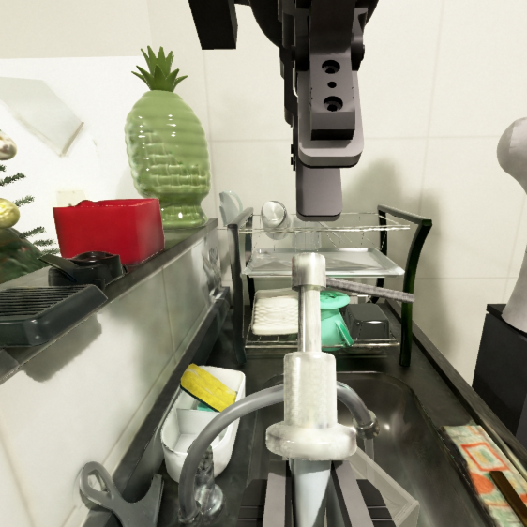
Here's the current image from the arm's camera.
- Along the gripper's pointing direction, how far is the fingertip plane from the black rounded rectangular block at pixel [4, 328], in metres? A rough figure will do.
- I'd say 0.14 m.
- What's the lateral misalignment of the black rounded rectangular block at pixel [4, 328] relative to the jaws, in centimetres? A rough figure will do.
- 22 cm to the left, approximately.
